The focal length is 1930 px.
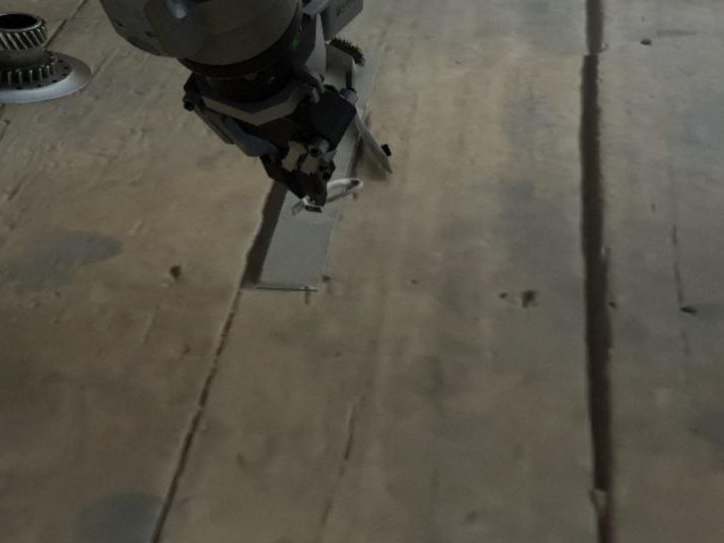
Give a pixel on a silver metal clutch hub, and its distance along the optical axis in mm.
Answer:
(14, 41), 1370 mm

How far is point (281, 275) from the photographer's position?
3.706ft

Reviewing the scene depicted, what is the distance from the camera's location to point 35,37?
1376mm

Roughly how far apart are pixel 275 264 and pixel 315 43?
8.22 inches

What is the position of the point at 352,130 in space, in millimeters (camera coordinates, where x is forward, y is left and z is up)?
(1332, 7, 97)

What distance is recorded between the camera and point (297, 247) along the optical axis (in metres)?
1.164

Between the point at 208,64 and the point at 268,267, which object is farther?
the point at 268,267

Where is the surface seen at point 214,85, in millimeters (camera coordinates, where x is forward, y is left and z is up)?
(967, 74, 93)

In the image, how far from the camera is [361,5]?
102.1 centimetres

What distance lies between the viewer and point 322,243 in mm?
1170

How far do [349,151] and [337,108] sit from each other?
1.019ft

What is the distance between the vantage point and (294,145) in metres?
0.997

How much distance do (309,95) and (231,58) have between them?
0.066 metres

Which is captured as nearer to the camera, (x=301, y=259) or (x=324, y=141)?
(x=324, y=141)

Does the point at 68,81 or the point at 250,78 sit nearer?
the point at 250,78

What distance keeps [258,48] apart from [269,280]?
0.236 m

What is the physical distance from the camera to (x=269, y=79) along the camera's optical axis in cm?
94.6

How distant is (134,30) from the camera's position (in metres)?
0.863
